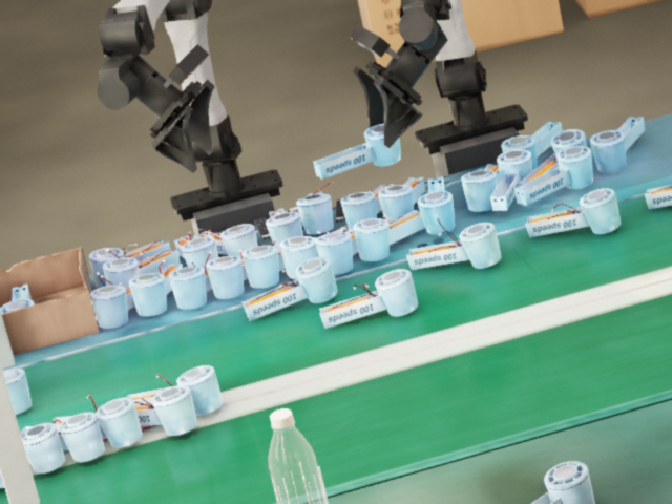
Prompt: does the water bottle at column 292, row 463 exceed 1 m in distance from the camera
[a] No [b] Yes
Response: [b] Yes

Prompt: I'd like the distance from the camera to the handheld fan at column 175, row 403.
[a] 3.71 m [b] 15.53 m [c] 1.82 m [d] 7.59 m
Response: [a] 3.71 m

Prompt: Check whether the distance from the camera to the surface at column 91, row 315 exceeds 2 m.
[a] No [b] Yes
Response: [b] Yes

